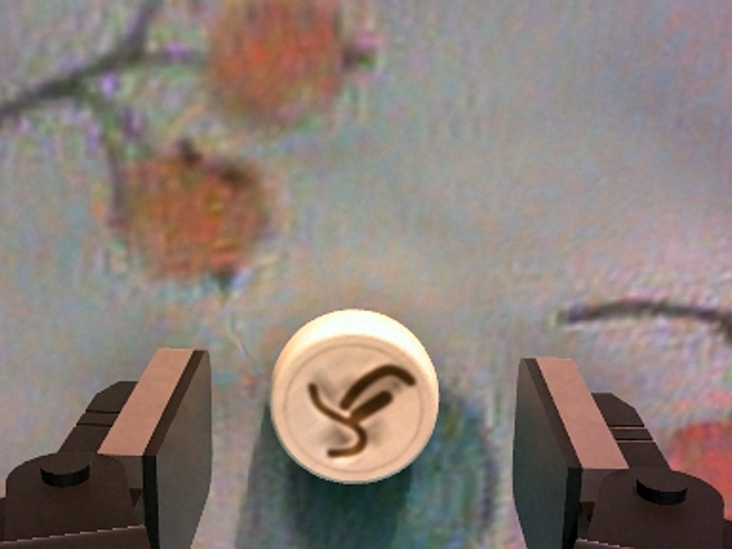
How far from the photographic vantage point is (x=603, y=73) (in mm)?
158

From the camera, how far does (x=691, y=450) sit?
174mm

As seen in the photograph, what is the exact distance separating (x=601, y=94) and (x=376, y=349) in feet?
0.158

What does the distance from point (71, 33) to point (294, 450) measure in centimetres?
6.8

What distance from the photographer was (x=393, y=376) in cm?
16.1

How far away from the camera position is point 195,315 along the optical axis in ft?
0.553

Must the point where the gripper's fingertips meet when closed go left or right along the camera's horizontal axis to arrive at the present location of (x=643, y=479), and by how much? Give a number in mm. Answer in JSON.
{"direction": "right", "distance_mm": 28}

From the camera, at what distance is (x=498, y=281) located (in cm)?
16.7

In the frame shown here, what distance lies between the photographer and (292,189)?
0.537 ft

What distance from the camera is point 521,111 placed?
16.0 centimetres

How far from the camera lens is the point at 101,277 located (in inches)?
6.57

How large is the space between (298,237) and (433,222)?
20 mm

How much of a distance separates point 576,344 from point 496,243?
0.020 metres

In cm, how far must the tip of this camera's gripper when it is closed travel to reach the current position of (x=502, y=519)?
3.6

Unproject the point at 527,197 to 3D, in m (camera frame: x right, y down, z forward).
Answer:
(0.023, -0.011, 0.163)

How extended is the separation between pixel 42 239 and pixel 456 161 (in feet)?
0.205

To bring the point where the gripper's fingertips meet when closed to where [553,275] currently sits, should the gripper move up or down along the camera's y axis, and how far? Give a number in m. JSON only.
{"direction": "up", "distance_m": 0.022}

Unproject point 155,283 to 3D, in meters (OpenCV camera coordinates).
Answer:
(-0.032, 0.001, 0.167)

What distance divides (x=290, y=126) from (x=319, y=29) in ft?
0.047

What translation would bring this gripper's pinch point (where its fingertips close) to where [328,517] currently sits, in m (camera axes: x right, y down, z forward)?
(-0.005, 0.017, 0.023)

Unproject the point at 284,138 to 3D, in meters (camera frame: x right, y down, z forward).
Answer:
(-0.012, -0.020, 0.161)

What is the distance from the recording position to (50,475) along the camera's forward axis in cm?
11.1
